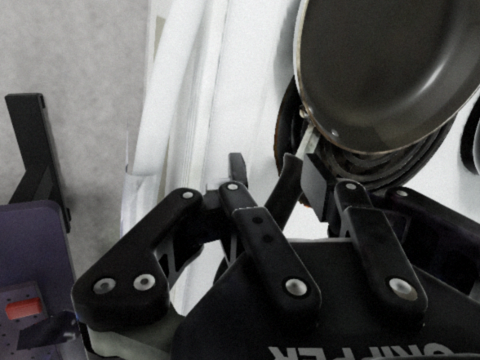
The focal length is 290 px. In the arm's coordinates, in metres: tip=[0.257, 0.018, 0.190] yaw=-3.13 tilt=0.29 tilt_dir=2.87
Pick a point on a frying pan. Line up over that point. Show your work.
Frying pan: pixel (440, 5)
Where the gripper would land: (217, 107)
Gap right in the picture ≈ 0.197 m
Gap up in the picture ≈ 0.084 m
Picture right, in the arm's axes = (cos(yaw), sin(yaw)) = (cos(-3.13), sin(-3.13)) = (-1.000, -0.012)
Picture up, in the arm's axes = (-sin(yaw), cos(yaw)) = (0.012, -1.000)
Move = gap right × picture right + gap up × picture up = 0.197 × (-1.000, -0.012) + 0.084 × (0.012, -1.000) = (-0.196, -0.086) m
Target = tip + move = (0.257, 0.018) + (-0.196, -0.086) = (0.061, -0.068) m
Distance to move = √((-0.196)² + (-0.086)²) = 0.214 m
Already lined up (within 0.02 m)? 0.214 ≥ 0.02, so no
